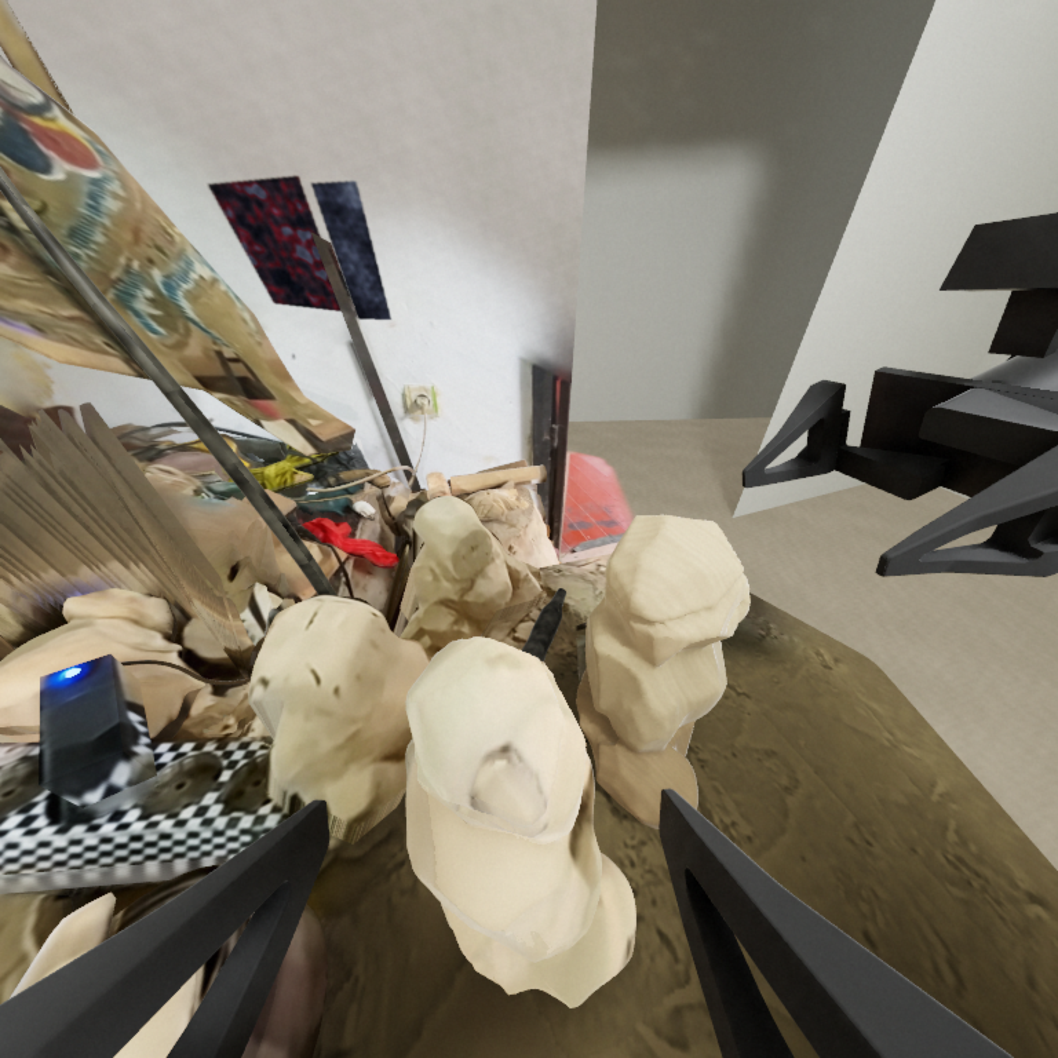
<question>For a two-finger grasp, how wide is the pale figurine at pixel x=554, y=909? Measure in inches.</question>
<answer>About 3.0 inches.</answer>
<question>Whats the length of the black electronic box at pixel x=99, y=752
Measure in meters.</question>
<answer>About 0.078 meters.</answer>
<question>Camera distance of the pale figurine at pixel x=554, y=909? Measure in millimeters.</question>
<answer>About 114 millimeters.</answer>
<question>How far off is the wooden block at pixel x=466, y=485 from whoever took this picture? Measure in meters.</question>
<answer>About 0.772 meters.</answer>
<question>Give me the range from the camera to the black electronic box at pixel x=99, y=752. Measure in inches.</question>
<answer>About 6.6 inches.</answer>
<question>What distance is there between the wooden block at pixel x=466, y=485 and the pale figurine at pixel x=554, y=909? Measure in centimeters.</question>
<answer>About 71.2 centimeters.</answer>
